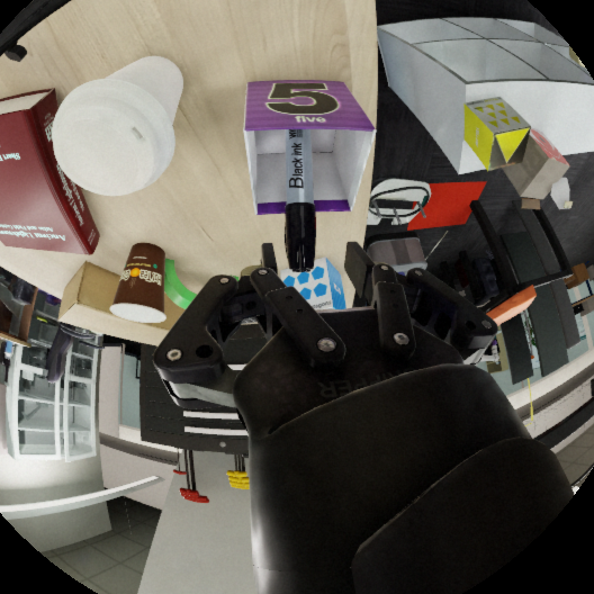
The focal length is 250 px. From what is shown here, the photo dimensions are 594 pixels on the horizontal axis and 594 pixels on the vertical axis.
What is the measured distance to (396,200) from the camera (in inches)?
61.54

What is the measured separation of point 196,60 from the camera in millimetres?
119

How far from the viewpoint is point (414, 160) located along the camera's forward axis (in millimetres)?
1219

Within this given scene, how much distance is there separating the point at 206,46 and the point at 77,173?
130 millimetres

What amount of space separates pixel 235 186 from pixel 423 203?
5.555ft

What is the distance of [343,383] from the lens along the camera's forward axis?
0.073 metres

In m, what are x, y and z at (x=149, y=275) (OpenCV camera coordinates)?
(-0.212, -0.028, 0.320)

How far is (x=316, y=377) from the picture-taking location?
0.075m

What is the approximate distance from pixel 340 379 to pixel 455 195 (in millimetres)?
1979

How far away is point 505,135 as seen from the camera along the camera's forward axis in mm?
315

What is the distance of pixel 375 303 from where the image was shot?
0.109 meters

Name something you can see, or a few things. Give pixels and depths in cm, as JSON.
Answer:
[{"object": "yellow grey box", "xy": [504, 132], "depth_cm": 30.8}, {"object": "carton", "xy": [527, 182], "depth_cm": 42.0}, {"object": "hardcover book", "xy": [11, 172], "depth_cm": 11.3}, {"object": "paper cup", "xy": [134, 284], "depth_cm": 30.2}]

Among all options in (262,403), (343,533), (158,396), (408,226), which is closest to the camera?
(343,533)

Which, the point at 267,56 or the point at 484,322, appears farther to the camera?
the point at 267,56

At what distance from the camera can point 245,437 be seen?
68.7 centimetres

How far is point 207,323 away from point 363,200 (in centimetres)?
27.8

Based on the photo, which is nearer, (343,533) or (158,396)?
(343,533)

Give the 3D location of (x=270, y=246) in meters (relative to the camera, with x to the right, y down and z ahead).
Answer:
(-0.016, -0.030, 0.151)
